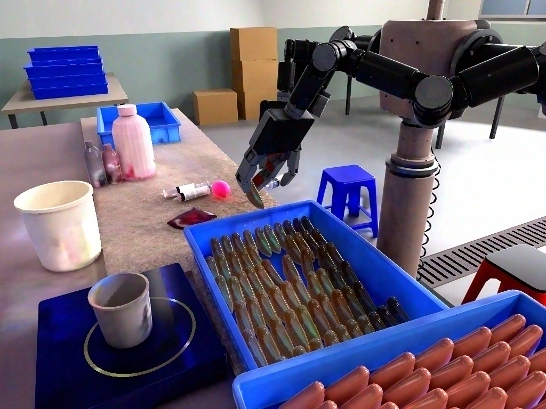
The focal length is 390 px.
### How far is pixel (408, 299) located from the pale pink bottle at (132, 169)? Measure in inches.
Approximately 47.0 inches.

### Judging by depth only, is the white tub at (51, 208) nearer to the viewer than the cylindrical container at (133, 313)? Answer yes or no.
No.

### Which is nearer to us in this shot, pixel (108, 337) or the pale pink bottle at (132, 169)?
Pixel (108, 337).

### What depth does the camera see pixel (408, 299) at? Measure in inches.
Approximately 32.9 inches.

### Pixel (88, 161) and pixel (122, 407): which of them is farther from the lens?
Pixel (88, 161).

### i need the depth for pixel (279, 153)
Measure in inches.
Approximately 39.4 inches.

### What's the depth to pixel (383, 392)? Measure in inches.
Approximately 22.9 inches.

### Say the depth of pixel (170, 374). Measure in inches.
Approximately 27.4 inches.

